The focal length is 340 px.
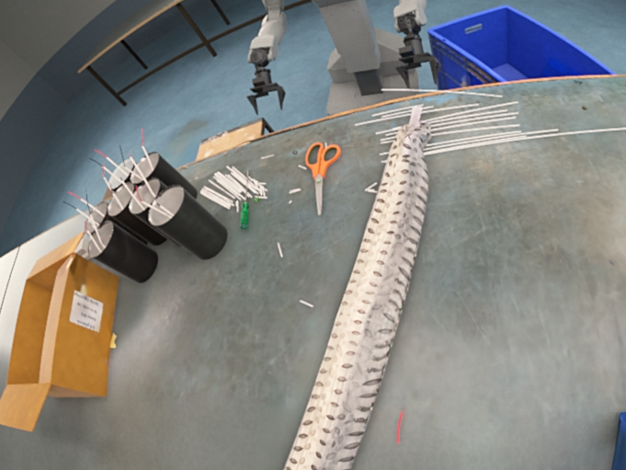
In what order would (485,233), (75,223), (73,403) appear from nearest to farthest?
(485,233)
(73,403)
(75,223)

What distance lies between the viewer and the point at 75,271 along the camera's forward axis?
0.694 meters

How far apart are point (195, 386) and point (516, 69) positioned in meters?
1.837

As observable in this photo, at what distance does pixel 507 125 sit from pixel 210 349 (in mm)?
772

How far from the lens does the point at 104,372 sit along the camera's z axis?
26.67 inches

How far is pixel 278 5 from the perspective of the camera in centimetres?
135.8

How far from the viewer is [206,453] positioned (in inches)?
20.18

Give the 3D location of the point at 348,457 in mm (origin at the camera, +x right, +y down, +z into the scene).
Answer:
(55, 319, 418)

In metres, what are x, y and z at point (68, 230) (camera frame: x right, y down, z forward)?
(-0.960, -0.043, 1.111)

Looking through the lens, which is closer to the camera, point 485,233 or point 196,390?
point 485,233

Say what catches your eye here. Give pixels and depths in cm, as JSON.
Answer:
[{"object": "black cylinder", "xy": [198, 231], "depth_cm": 66.3}, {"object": "open carton", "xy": [76, 312], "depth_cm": 66.0}, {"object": "orange scissors", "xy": [318, 175], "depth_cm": 72.9}]

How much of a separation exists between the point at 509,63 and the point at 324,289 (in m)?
1.575

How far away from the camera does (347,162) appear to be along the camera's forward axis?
2.387ft

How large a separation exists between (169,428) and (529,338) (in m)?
0.674

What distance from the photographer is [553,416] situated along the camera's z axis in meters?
0.360

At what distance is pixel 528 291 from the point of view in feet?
1.532

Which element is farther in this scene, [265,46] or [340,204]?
[265,46]

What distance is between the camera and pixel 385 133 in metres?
0.732
